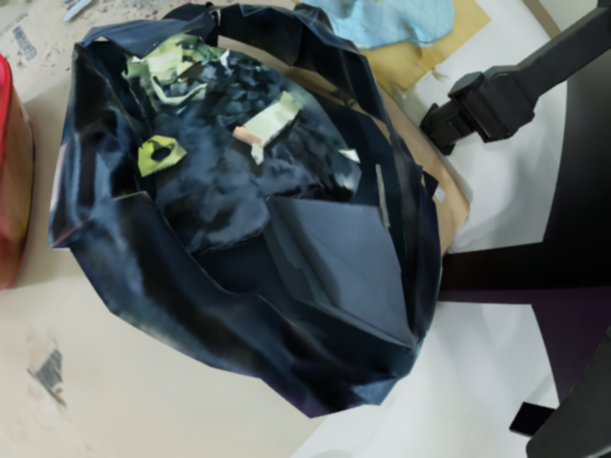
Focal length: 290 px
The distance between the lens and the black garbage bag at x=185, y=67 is 19.4 centimeters.
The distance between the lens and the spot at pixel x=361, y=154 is 27.4 centimeters.
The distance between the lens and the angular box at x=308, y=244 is 16.0 centimeters.
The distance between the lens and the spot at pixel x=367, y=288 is 17.1 centimeters.
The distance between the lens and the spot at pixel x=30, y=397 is 15.4 centimeters.
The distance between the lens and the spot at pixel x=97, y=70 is 15.3 centimeters.
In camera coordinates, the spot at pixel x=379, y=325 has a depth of 16.4 centimeters.
